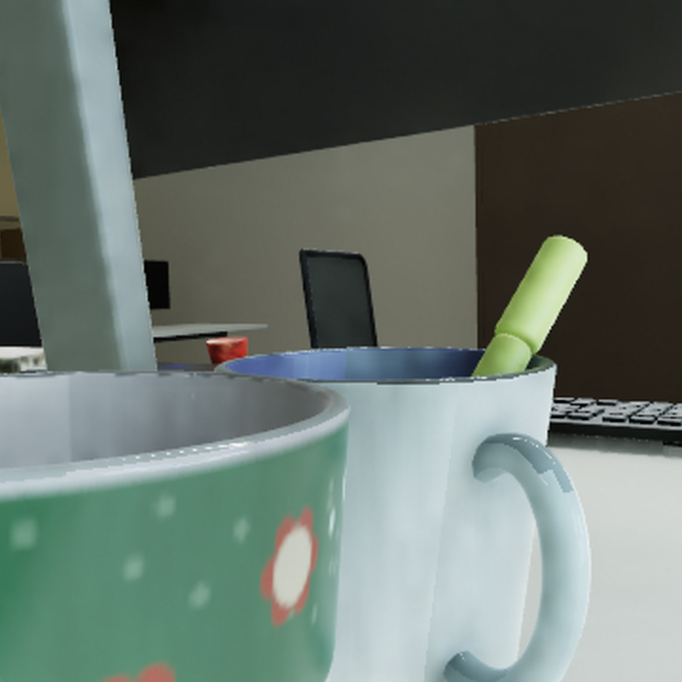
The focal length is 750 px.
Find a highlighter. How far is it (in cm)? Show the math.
Position in the image: (561, 266)
Edge pixels: (510, 301), (552, 324)
Size in the image = √((552 - 510)² + (324 - 301)²) = 48 px
Actual size ≈ 1.6 cm
Depth = focal length · actual size / size in the image = 750 · 1.6 / 48 = 25.0 cm
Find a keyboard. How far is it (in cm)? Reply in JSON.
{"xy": [622, 421], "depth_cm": 55.2}
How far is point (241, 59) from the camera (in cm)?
40.3
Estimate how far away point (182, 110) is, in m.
0.444
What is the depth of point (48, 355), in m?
0.348
